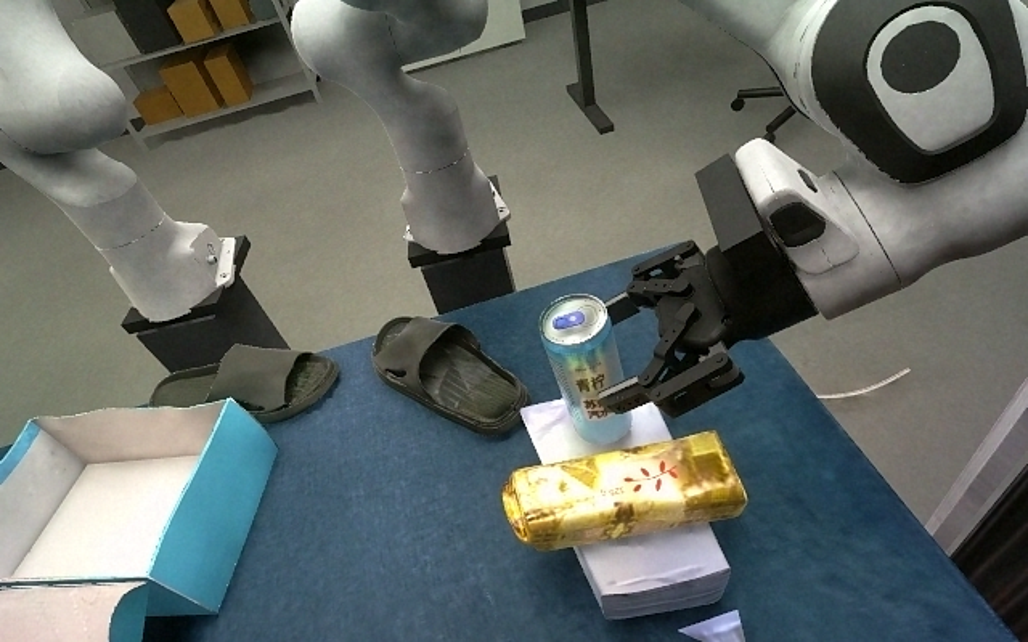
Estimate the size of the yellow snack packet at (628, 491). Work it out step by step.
Real size ≈ 17.9 cm
Opposite edges: (507, 516), (735, 471)
Size in pixels = √((735 − 507)² + (516 − 471)²) = 232 px
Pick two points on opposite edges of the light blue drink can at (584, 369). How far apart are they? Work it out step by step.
Real size ≈ 5.3 cm
Opposite edges: (555, 377), (619, 361)
Size in pixels = √((619 − 555)² + (377 − 361)²) = 66 px
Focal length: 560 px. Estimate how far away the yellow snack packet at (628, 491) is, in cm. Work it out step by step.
Distance = focal length × real size ÷ size in pixels = 560 × 17.9 ÷ 232 = 43.2 cm
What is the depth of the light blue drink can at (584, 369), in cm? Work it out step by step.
Distance = focal length × real size ÷ size in pixels = 560 × 5.3 ÷ 66 = 45.0 cm
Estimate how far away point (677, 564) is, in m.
0.425
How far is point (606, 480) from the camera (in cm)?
43.0
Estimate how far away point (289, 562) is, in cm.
58.7
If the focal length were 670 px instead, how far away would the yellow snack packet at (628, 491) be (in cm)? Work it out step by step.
Distance = focal length × real size ÷ size in pixels = 670 × 17.9 ÷ 232 = 51.7 cm
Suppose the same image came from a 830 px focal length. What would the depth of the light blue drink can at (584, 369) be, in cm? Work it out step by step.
Distance = focal length × real size ÷ size in pixels = 830 × 5.3 ÷ 66 = 66.7 cm
